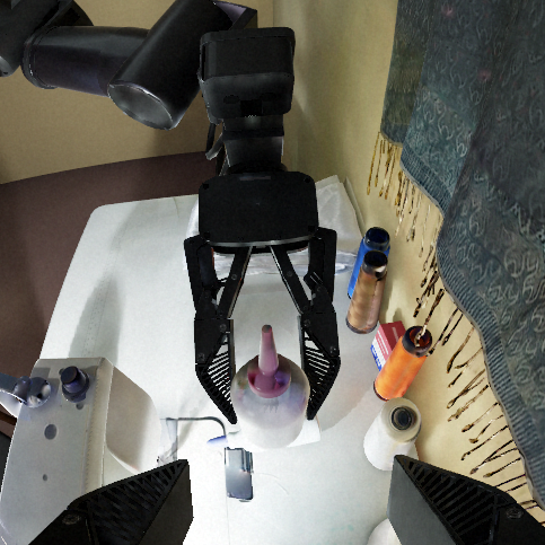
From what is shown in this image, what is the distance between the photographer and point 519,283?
0.196 meters

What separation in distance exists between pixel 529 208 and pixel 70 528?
0.246 meters

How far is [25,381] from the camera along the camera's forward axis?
206 millimetres

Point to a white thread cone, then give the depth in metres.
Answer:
(380, 445), 0.338 metres

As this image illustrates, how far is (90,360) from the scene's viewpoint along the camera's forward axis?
0.240 metres

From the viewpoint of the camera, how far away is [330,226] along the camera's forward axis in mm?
599

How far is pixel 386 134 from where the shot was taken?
382mm

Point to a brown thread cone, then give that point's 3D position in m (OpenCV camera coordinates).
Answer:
(362, 305), at (0.119, 0.044, 0.472)

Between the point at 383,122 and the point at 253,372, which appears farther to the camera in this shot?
the point at 383,122

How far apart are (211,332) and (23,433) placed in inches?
6.14

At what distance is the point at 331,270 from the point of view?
25.3 centimetres

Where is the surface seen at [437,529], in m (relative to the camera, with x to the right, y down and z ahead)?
(0.042, 0.067, 0.072)

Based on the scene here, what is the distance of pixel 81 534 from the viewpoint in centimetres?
6.5

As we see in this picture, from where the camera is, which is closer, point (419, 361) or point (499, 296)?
point (499, 296)

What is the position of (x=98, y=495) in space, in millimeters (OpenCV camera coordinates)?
(-50, 64, 84)

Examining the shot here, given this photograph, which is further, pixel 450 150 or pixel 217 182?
pixel 450 150

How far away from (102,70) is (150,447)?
342mm

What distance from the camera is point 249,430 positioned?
21.6 centimetres

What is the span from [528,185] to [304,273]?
40.0 centimetres

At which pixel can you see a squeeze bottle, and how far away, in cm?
(255, 423), 19.9 cm
